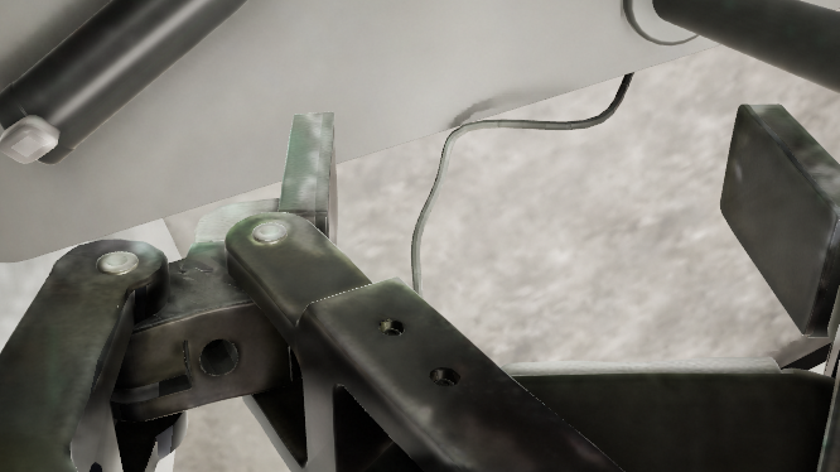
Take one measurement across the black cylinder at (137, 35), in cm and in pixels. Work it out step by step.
Real span ≈ 3.8 cm
Edges: (109, 2), (166, 70)
Span in pixels = √((166 - 109)² + (70 - 2)²) = 89 px
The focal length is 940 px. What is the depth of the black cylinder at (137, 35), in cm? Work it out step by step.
Distance = focal length · real span / span in pixels = 940 · 3.8 / 89 = 40.1 cm
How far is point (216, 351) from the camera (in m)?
0.12
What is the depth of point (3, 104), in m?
0.42
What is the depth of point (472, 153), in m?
1.42
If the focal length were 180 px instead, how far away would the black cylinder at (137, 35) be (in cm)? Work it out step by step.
Distance = focal length · real span / span in pixels = 180 · 3.8 / 89 = 7.7 cm
